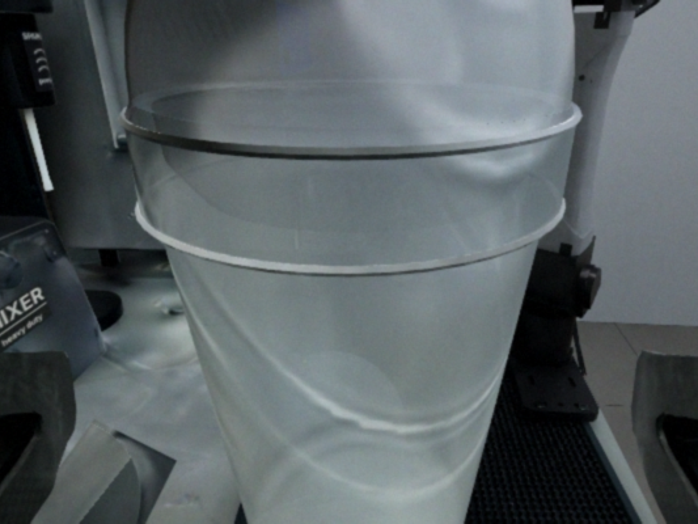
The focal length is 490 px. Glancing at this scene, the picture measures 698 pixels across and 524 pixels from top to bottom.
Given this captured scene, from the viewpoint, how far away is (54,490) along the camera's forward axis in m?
0.212

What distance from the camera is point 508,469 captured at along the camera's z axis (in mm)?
397

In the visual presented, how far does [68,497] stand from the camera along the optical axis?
212mm

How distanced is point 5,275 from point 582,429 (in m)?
0.533

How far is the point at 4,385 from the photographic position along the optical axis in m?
0.071

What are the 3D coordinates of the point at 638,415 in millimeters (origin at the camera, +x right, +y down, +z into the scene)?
(49, 26, 80)

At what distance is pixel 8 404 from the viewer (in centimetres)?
7.1

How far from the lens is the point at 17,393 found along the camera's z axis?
0.240 feet

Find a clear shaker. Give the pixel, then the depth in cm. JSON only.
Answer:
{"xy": [375, 422], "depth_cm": 9.5}

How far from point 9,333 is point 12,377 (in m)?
0.461

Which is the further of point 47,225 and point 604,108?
point 47,225

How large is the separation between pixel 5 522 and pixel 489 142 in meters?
0.086

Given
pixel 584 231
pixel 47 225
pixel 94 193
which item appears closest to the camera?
pixel 584 231

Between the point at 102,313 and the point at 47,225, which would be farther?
the point at 102,313

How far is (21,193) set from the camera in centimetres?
59.4

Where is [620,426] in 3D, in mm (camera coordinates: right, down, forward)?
(950, 575, 1656)

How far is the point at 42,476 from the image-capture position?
0.253 feet
